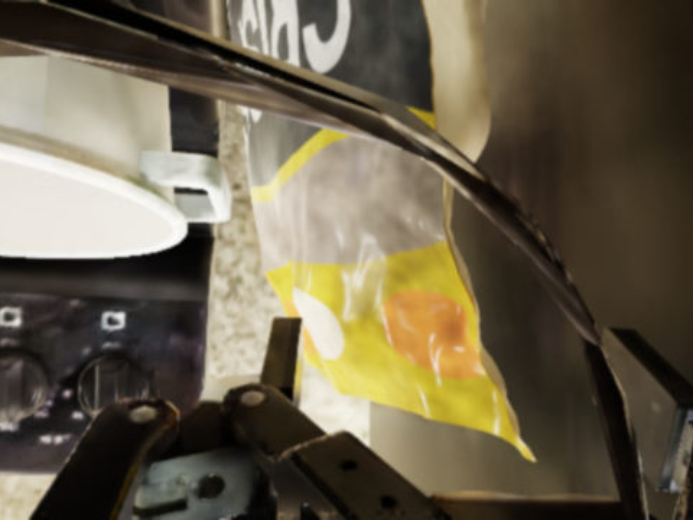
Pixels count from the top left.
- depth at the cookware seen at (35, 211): 32 centimeters
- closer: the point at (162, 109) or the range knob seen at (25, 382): the point at (162, 109)
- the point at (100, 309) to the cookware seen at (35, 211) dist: 16 centimeters
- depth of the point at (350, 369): 16 centimeters
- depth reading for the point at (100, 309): 47 centimeters
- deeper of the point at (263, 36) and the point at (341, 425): the point at (341, 425)
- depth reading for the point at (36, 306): 46 centimeters
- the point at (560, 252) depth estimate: 24 centimeters
